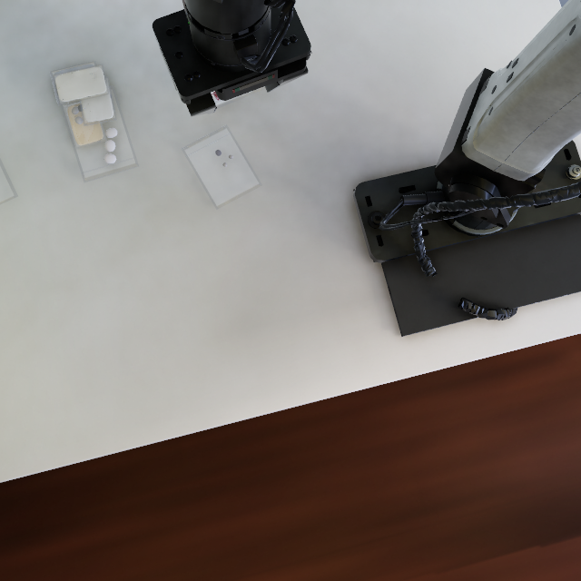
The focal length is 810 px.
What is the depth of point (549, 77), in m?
0.431
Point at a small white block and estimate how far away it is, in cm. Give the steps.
Location: (85, 85)
Endpoints: (54, 90), (107, 78)
Size in the image = √((107 - 54)² + (90 - 78)²) = 54 px
Physical size ≈ 4.5 cm
Depth = focal length · physical size / size in the image = 810 · 4.5 / 54 = 67.5 cm
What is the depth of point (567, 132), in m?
0.477
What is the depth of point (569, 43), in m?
0.400
